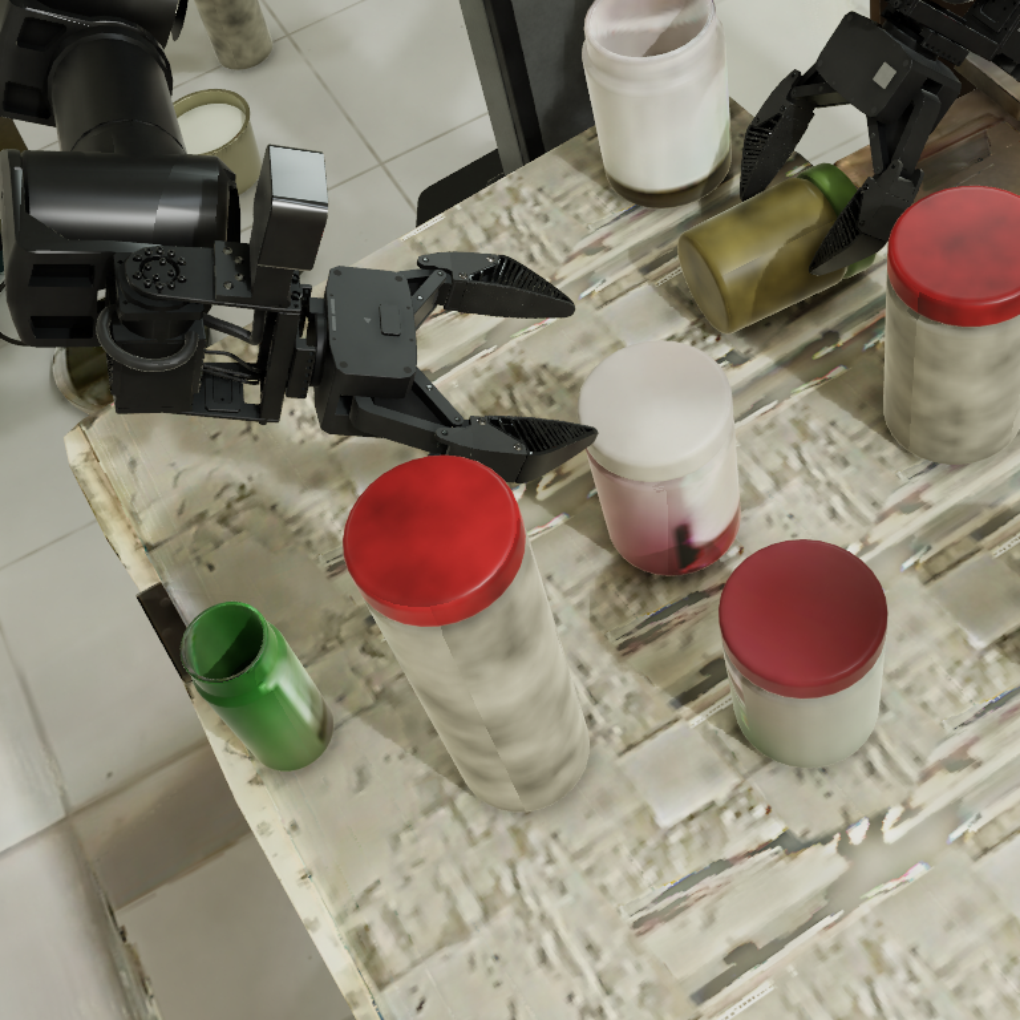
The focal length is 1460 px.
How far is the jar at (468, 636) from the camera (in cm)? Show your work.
Real size ≈ 8.5 cm
Edge pixels: (397, 660), (550, 609)
Size in pixels = √((550 - 397)² + (660 - 609)²) = 161 px
Depth = focal length · real size / size in pixels = 1460 · 8.5 / 161 = 77.1 cm
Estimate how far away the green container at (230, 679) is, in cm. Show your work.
Real size ≈ 5.8 cm
Edge pixels: (221, 718), (294, 653)
Size in pixels = √((294 - 221)² + (718 - 653)²) = 98 px
Depth = focal length · real size / size in pixels = 1460 · 5.8 / 98 = 86.4 cm
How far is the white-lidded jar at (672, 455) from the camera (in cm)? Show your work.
Real size ≈ 9.0 cm
Edge pixels: (592, 476), (735, 440)
Size in pixels = √((735 - 592)² + (476 - 440)²) = 147 px
Depth = focal length · real size / size in pixels = 1460 · 9.0 / 147 = 89.4 cm
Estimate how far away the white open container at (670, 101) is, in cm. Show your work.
Real size ≈ 10.2 cm
Edge pixels: (592, 106), (728, 98)
Size in pixels = √((728 - 592)² + (106 - 98)²) = 136 px
Depth = focal length · real size / size in pixels = 1460 · 10.2 / 136 = 109.5 cm
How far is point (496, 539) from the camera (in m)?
0.688
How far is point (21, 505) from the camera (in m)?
2.103
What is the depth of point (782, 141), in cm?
105.6
